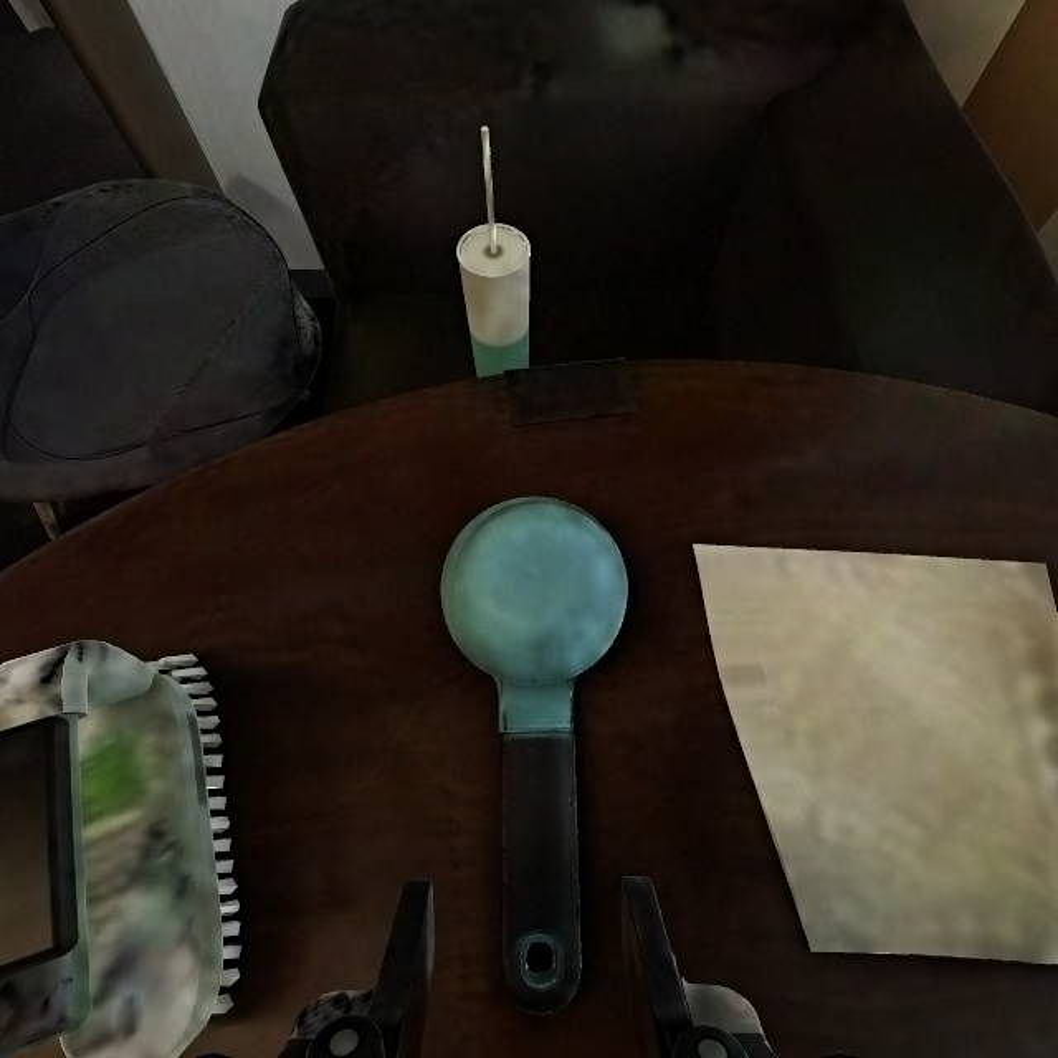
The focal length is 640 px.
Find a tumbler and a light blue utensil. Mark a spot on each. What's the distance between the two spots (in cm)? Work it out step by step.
Tumbler: pixel (496, 349), depth ≈ 88.4 cm
Light blue utensil: pixel (543, 556), depth ≈ 18.6 cm
Difference in the image plane ≈ 26.2 cm
Depth difference = 88.4 - 18.6 = 69.8 cm
Distance = sqrt(difference in the image plane^2 + depth difference^2) = sqrt(26.2^2 + 69.8^2) = 74.6 cm
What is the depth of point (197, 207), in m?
1.192
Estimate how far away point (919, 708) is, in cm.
20.4
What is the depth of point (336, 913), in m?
0.182
